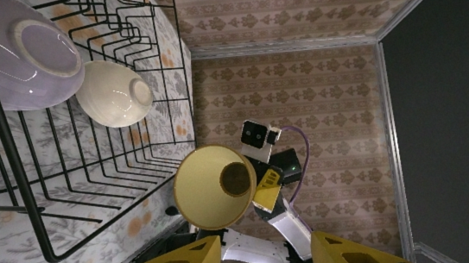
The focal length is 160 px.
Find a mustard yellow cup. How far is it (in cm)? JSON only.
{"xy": [205, 184], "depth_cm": 19.0}
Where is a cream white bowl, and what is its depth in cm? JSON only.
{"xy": [117, 108], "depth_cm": 26.0}
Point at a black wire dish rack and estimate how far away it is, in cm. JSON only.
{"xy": [3, 124], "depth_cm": 11.3}
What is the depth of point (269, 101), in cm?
80.5
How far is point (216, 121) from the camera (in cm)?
79.9
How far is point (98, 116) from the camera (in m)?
0.257
